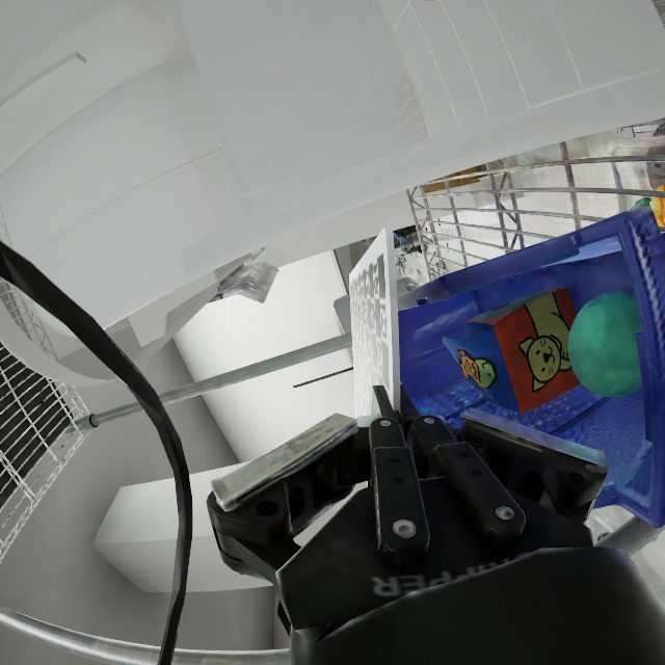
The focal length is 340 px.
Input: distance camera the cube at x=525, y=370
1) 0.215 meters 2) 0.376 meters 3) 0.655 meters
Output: 1)
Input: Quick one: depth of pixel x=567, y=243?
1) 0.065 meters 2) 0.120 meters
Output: 2)
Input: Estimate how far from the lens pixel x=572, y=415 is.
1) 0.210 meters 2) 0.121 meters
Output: 1)
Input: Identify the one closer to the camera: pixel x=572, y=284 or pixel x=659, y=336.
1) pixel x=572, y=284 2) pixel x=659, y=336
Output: 2)
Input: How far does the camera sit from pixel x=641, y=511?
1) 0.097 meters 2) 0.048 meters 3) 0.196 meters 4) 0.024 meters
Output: 1)
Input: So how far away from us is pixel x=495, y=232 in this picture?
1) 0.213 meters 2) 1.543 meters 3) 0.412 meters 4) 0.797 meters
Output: 2)
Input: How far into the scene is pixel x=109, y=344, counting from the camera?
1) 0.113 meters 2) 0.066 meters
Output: 2)
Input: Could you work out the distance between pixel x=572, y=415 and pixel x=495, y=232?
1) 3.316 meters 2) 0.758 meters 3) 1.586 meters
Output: 3)
